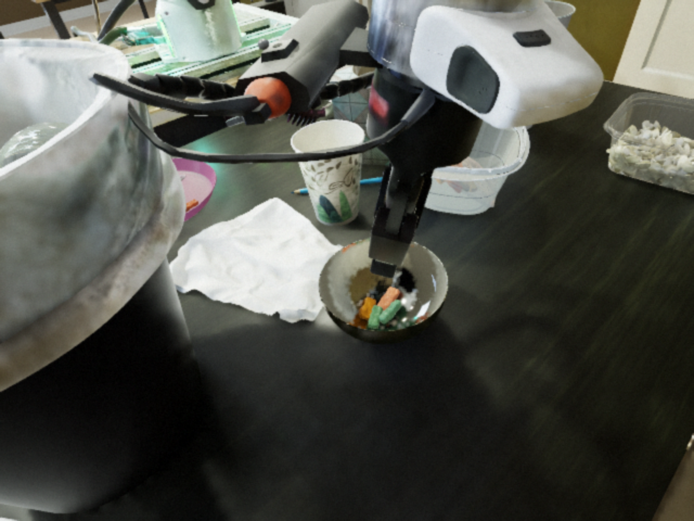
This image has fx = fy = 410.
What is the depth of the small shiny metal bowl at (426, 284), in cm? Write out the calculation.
Physical size ≈ 12.5 cm
Edge pixels: (318, 291), (447, 291)
Apparent size = 447 - 318 = 129 px
Depth = focal length × physical size / apparent size = 410 × 12.5 / 129 = 39.7 cm
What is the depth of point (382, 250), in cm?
29.5
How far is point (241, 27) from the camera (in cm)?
99.3
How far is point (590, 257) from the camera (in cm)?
47.0
